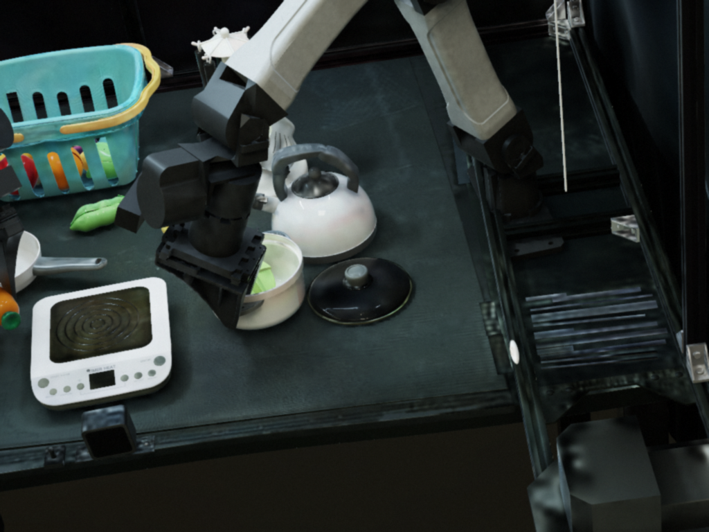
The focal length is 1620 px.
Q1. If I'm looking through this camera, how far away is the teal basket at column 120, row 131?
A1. 2.01 meters.

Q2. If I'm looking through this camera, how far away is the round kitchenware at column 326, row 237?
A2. 1.87 meters.

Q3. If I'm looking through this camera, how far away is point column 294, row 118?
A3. 2.16 meters.

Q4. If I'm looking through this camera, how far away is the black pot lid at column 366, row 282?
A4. 1.82 meters.

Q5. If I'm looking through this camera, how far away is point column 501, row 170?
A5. 1.83 meters.

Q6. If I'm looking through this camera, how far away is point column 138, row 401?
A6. 1.73 meters.

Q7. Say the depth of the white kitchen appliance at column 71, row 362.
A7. 1.74 meters.

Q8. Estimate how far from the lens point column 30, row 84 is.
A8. 2.13 meters.

